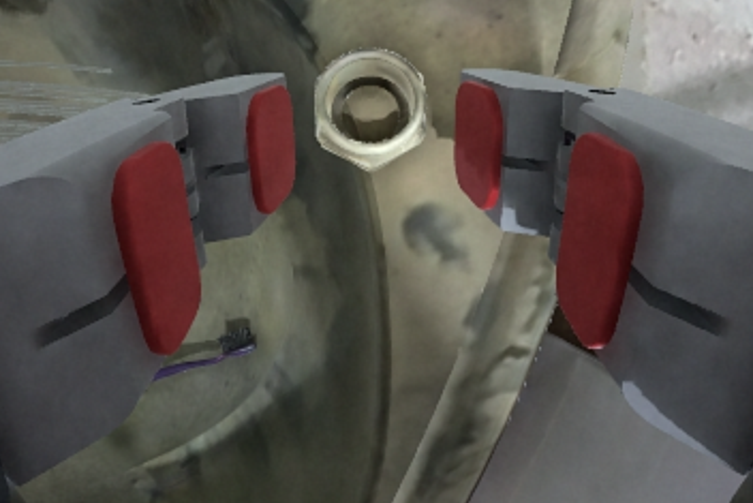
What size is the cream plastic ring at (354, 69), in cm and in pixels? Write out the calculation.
Real size ≈ 4.3 cm
Edge pixels: (370, 47), (370, 171)
Size in the image = 171 - 47 = 124 px
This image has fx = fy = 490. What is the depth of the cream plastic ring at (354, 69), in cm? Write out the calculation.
Distance = focal length * real size / size in the image = 490 * 4.3 / 124 = 17.0 cm
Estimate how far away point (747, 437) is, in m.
0.041
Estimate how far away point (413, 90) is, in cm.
16.3
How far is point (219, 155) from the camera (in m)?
0.106
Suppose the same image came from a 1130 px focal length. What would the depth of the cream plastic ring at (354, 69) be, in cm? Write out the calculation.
Distance = focal length * real size / size in the image = 1130 * 4.3 / 124 = 39.2 cm
